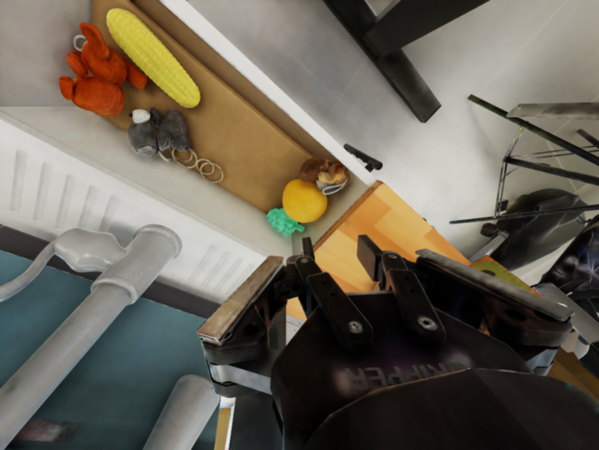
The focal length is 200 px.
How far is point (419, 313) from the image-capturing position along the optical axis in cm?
7.3

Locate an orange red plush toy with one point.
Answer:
(103, 62)

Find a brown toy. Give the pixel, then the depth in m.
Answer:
(323,169), 0.254 m

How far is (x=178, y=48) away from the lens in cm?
21.0

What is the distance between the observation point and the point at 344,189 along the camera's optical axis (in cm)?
28.0

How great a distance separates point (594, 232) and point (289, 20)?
1.18m

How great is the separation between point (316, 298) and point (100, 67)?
0.29 metres

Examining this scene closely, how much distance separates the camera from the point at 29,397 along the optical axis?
0.342 feet

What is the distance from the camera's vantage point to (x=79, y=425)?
0.13 m

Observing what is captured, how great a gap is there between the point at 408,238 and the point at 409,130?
26.01 inches

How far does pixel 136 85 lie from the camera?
212mm

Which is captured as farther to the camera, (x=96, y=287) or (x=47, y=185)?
(x=47, y=185)

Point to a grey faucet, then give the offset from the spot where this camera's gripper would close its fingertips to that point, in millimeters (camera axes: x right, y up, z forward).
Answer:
[108, 259], offset (-201, -14, 7)

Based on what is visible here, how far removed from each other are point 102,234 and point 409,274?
24.8 centimetres

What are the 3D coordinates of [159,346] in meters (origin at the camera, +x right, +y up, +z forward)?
(-0.133, -0.115, 0.186)

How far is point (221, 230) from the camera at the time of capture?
242 mm

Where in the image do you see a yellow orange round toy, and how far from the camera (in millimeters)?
(296,204), 265 millimeters

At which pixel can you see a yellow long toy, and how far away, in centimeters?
(128,24), 18.1 centimeters

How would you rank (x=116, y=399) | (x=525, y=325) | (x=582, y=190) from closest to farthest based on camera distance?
1. (x=525, y=325)
2. (x=116, y=399)
3. (x=582, y=190)

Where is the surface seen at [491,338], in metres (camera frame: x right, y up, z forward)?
(0.068, -0.040, 0.069)

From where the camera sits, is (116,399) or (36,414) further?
(116,399)

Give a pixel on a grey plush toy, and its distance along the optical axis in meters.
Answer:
(170, 130), 0.240 meters

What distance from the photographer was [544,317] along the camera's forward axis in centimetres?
7.4
